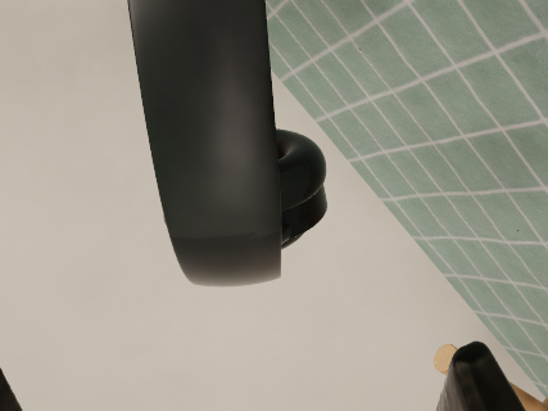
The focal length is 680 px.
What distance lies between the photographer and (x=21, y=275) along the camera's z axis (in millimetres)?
547

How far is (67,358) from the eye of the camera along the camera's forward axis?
21.76 inches

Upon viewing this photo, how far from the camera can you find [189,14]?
13.1 centimetres

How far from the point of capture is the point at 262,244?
0.549 ft

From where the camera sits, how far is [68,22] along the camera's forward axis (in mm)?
566

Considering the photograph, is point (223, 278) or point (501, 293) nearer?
point (223, 278)

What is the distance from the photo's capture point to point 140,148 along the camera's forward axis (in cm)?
57.7

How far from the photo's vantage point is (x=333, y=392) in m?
0.611

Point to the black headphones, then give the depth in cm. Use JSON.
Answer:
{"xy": [212, 149], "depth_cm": 14.3}

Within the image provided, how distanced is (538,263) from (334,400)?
22.5 centimetres

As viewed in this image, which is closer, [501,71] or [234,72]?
[234,72]

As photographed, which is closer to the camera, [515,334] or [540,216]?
[540,216]

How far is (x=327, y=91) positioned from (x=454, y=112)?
14.7cm

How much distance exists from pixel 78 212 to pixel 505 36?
36.1cm

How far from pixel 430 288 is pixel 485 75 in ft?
0.990

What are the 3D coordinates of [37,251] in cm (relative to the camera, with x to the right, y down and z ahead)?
(-18.9, 3.6, 55.1)

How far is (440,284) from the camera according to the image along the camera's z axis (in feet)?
2.117

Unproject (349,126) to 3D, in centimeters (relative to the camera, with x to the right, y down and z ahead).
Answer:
(6.4, -6.6, 57.4)
